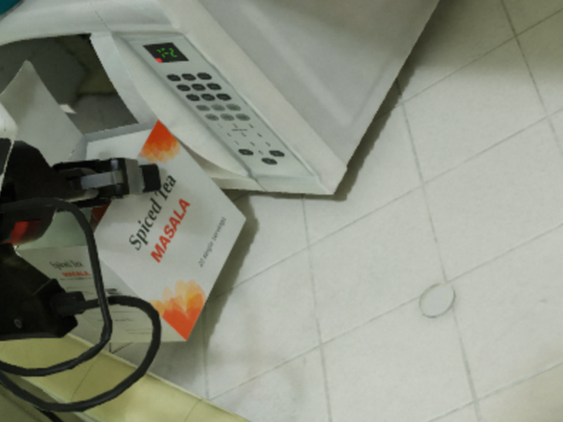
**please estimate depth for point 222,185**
104.0 centimeters

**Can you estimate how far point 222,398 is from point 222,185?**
21.6 centimeters

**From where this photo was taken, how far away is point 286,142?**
91.1 centimeters

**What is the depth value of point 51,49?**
96.7 centimeters

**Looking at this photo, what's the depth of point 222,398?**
91.1 centimeters

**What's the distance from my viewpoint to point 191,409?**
91.6 centimeters

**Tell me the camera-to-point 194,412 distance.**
91.2 centimeters

